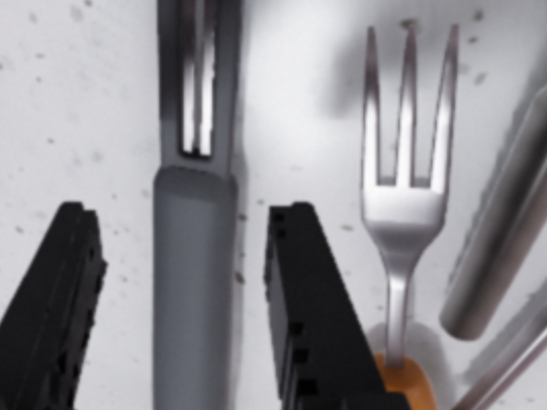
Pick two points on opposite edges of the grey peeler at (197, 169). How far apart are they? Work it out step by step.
Real span ≈ 1.7 cm
Endpoints: (157, 169), (232, 170)
Span in pixels = √((232 − 157)² + (170 − 169)²) = 75 px
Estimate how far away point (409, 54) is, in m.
0.093
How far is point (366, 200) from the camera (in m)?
0.113
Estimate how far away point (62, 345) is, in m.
0.065
